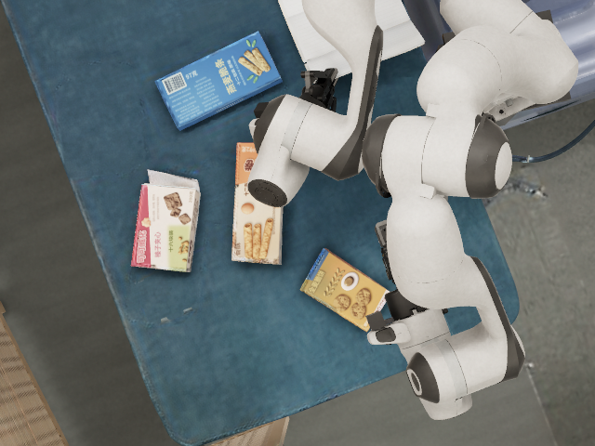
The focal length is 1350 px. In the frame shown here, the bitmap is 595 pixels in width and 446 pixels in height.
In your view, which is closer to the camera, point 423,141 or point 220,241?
point 423,141

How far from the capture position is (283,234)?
2.50m

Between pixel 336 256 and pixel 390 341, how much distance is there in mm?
310

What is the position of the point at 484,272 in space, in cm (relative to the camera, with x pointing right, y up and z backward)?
(27.9, -7.4, -200.9)

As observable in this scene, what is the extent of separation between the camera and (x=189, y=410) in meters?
2.48

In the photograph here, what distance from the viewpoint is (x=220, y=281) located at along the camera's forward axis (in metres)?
2.50

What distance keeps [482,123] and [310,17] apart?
32.9 centimetres

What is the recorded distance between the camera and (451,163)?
1878 mm

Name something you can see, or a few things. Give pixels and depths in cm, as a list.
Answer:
- blue cookie box [189, 89]: 248.0 cm
- yellow brown snack box [346, 301]: 246.8 cm

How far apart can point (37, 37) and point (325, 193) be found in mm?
616

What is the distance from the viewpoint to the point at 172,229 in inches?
97.03

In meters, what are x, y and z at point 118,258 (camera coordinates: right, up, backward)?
(-0.333, -0.067, -2.503)

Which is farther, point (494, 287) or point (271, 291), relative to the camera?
point (271, 291)

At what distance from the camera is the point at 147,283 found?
2.50 m

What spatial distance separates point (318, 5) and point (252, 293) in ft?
2.20

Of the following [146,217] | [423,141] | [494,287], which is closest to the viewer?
[423,141]

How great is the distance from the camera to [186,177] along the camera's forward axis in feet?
8.23

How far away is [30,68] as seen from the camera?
2.53 meters
